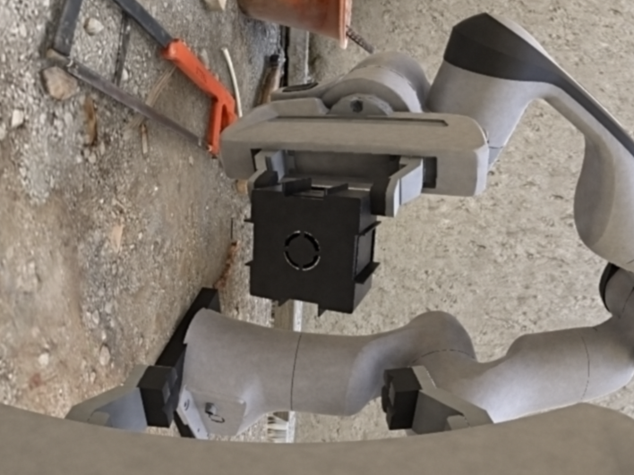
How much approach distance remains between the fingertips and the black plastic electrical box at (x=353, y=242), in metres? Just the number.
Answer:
0.078
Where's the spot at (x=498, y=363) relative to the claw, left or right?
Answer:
right
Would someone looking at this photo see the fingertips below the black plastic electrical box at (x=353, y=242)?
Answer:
yes
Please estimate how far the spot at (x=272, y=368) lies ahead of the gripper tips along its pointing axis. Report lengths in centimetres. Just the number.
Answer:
30.1
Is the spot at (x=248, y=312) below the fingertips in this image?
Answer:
no
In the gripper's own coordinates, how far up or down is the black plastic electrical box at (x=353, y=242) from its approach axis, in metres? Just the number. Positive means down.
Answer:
-0.032
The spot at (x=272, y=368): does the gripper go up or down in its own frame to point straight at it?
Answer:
down
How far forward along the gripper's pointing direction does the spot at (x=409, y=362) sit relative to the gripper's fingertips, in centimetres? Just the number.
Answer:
31.7
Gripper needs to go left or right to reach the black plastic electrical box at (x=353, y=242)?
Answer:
right
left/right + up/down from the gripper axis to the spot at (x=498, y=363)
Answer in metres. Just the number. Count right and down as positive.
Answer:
0.254, 0.178
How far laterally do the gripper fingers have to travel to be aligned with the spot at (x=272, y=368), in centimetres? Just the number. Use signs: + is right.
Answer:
-1.7
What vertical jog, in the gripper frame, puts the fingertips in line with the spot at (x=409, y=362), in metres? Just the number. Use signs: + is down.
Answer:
0.203
